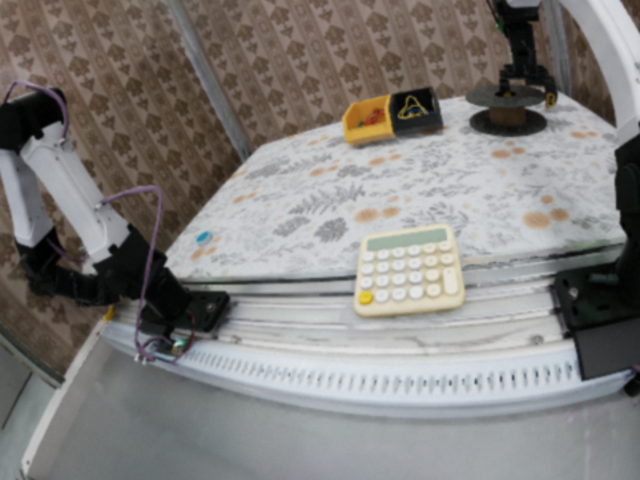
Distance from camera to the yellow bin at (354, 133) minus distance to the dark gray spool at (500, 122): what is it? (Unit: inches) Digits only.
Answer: 5.7
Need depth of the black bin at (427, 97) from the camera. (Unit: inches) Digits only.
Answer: 26.8
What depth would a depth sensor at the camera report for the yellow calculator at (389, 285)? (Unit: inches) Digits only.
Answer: 12.4
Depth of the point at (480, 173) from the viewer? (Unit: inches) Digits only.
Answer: 16.8
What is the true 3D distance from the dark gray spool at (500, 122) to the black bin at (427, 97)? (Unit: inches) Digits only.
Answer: 9.2
